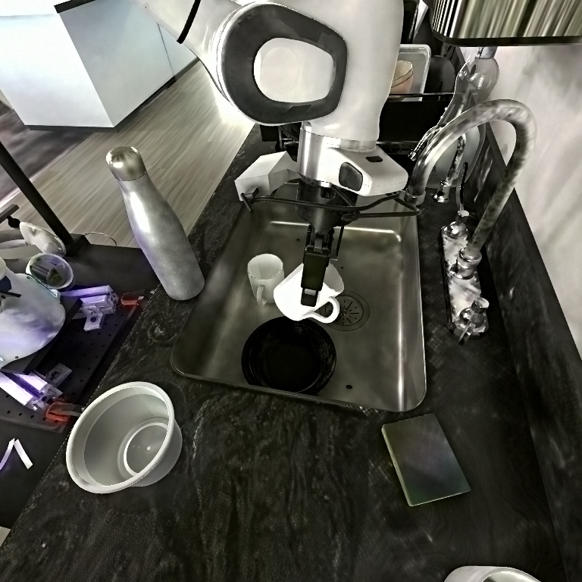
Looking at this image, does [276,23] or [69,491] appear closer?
[276,23]

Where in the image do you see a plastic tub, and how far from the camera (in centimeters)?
[137, 412], 43.0 centimeters

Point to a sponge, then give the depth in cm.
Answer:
(406, 445), 38.4 cm

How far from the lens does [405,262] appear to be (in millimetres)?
742

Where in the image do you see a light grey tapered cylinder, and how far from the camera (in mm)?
(166, 258), 490 mm

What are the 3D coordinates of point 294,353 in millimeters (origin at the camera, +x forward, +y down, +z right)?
(651, 127, 7)

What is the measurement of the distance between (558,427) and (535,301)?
0.156m

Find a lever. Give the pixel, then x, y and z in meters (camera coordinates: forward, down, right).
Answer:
[463,217], at (0.571, -0.132, 0.307)

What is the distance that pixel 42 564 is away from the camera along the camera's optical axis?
0.351m

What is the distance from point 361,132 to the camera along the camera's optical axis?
327 mm

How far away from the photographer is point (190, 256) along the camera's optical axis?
52.5 cm

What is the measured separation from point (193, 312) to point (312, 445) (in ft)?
0.987

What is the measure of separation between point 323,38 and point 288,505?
1.543ft

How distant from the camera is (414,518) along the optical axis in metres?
0.355

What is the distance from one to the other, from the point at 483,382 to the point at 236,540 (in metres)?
0.373

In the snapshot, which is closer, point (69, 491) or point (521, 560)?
point (521, 560)

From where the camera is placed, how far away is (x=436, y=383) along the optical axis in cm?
44.9

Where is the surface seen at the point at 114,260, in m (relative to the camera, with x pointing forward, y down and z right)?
(0.839, -0.080, -0.464)

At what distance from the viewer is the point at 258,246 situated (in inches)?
33.53

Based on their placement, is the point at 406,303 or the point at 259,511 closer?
the point at 259,511

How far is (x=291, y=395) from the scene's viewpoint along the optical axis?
0.452 meters
